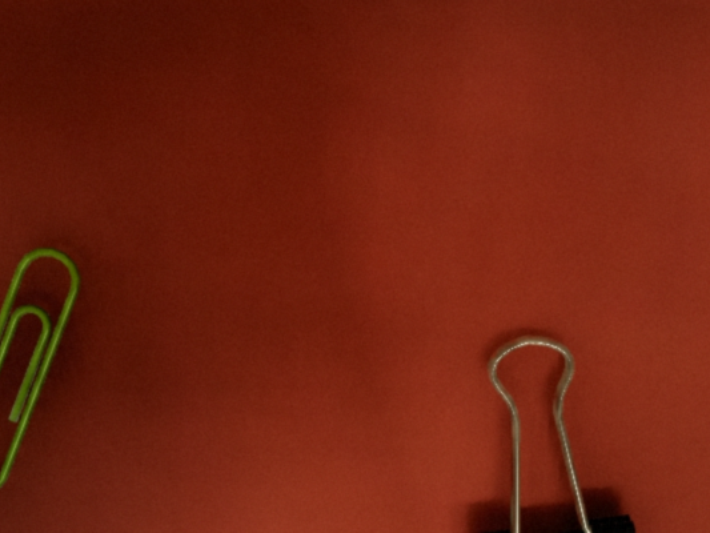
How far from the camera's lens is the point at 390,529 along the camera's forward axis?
124 millimetres

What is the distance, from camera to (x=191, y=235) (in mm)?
116

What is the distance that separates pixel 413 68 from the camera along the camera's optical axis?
0.357ft

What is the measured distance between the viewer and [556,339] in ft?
0.386

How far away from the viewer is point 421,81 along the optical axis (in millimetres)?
109

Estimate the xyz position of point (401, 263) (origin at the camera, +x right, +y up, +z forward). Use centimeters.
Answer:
(0.5, 0.0, 11.6)

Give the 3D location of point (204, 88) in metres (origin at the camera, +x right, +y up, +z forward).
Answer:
(-0.016, 0.019, 0.111)

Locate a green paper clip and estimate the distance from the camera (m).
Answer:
(59, 253), 0.115 m

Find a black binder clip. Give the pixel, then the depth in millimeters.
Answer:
[621, 527], 118 millimeters

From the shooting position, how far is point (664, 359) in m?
0.118

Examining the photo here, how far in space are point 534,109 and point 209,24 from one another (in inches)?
1.41

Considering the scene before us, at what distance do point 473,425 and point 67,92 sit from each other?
6.0 cm

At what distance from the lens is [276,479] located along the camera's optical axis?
0.123 meters

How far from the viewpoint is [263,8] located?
108mm

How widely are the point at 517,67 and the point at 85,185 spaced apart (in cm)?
4.9

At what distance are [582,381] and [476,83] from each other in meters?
0.037
